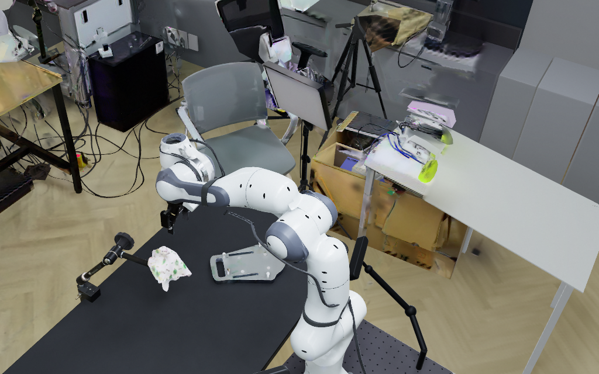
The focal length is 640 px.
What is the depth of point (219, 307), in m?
2.291
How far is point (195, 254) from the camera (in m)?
2.476
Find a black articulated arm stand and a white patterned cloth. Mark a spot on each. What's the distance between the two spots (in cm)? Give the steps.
Black articulated arm stand: at (128, 242), depth ≈ 220.3 cm
White patterned cloth: at (169, 261), depth ≈ 208.4 cm
Gap across the image ≈ 17.2 cm
Depth gap = 220.3 - 208.4 = 11.9 cm
Total distance = sqrt(gap across the image^2 + depth gap^2) = sqrt(17.2^2 + 11.9^2) = 20.9 cm
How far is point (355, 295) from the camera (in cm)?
182.1
